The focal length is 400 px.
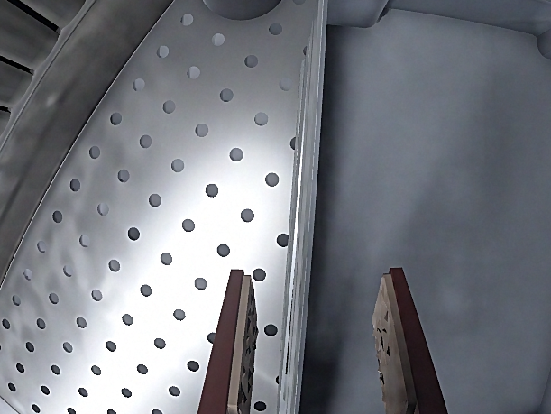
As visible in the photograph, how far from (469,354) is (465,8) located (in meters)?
0.180

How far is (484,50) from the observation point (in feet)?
0.572

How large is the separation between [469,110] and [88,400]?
40.5cm

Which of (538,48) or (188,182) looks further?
(188,182)

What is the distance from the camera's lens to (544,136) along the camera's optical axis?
176 mm

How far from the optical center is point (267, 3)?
0.936 ft

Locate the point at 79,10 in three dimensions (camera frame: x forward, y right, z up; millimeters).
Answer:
(219, -134, 127)

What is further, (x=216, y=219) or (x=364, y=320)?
(x=216, y=219)

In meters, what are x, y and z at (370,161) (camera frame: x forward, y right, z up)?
(0.180, 0.044, 0.021)

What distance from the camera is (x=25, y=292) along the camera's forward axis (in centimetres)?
32.9

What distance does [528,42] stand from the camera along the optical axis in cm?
17.3

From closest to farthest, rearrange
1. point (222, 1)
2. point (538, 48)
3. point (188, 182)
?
point (538, 48), point (222, 1), point (188, 182)

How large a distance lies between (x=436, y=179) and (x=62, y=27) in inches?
9.80

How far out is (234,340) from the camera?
89 millimetres

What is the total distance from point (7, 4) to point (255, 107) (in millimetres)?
202

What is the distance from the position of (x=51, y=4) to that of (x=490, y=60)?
0.257 metres

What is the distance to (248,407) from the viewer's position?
9.0cm

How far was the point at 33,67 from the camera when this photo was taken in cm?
21.9

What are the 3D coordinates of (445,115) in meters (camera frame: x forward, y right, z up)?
(0.177, 0.083, 0.044)

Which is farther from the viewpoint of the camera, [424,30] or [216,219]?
[216,219]

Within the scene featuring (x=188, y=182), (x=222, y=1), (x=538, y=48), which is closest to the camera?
(x=538, y=48)

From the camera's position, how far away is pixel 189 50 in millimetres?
309

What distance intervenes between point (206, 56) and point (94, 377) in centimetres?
31.5
